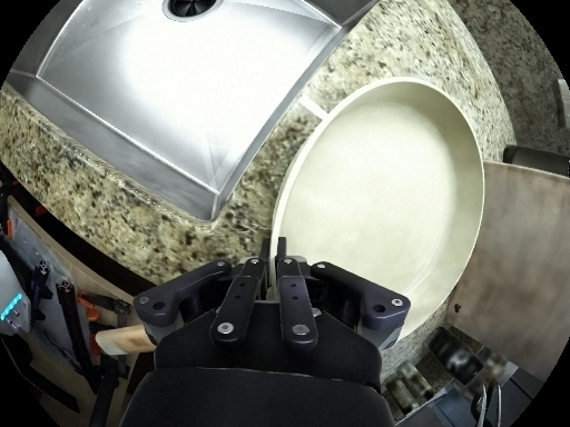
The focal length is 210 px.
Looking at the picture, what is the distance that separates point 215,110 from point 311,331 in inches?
12.79

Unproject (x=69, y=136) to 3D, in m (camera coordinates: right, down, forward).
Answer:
(-0.232, -0.083, 0.135)

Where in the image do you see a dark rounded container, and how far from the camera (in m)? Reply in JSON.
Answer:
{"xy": [448, 355], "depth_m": 0.305}

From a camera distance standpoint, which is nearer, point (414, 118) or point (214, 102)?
point (414, 118)

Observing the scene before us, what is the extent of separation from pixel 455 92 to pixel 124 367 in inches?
31.97

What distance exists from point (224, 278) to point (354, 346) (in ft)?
0.248

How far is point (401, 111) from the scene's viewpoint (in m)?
0.183

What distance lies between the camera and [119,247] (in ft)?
0.560

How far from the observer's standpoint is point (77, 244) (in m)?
0.876

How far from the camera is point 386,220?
0.213m

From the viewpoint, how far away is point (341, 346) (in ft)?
0.207

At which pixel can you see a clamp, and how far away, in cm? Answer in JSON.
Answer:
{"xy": [96, 299], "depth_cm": 24.0}

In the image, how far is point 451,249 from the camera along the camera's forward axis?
0.242 metres

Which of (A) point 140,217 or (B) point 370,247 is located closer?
(A) point 140,217

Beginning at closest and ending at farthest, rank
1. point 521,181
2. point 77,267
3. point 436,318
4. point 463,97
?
point 521,181
point 463,97
point 77,267
point 436,318

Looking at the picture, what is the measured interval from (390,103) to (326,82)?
0.216 ft

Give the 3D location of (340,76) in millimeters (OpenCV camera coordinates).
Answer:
(53, -132, 172)

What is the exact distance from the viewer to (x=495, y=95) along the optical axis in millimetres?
229

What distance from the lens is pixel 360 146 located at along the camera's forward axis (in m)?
0.182
